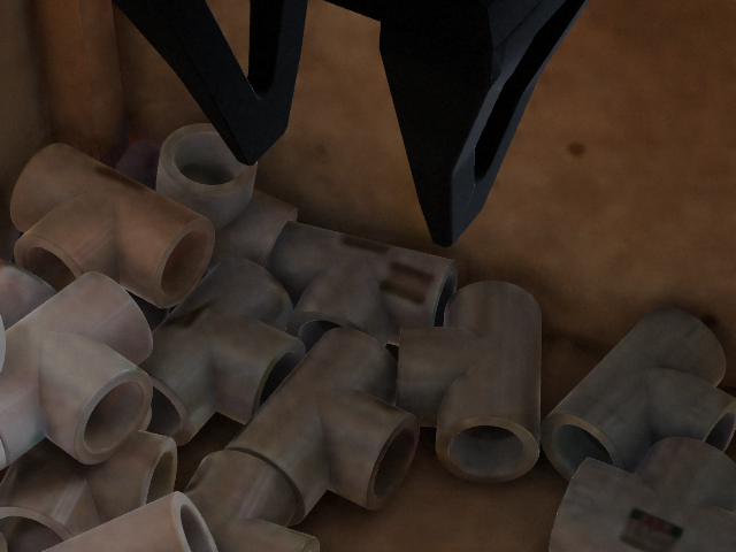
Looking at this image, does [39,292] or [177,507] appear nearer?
[177,507]

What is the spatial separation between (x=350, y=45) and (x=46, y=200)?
113mm

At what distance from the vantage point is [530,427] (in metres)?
0.601

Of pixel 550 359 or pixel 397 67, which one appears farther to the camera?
pixel 550 359

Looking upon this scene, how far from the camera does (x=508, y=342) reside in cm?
62.0

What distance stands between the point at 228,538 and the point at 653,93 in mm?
187

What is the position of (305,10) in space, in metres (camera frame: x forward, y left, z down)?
(0.384, 0.013, -0.054)

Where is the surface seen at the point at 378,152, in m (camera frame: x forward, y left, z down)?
(0.639, -0.004, -0.042)

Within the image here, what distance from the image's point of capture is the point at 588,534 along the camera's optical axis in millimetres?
573

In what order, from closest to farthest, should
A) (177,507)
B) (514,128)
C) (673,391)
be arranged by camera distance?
(514,128), (177,507), (673,391)

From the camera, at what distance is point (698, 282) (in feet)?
2.048

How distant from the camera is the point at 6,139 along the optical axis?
2.066 feet

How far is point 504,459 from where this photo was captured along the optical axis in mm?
618

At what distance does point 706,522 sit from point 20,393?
0.685 feet

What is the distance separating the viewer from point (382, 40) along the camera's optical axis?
0.304 m

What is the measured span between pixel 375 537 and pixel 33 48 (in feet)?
0.651

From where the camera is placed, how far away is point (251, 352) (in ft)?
2.019
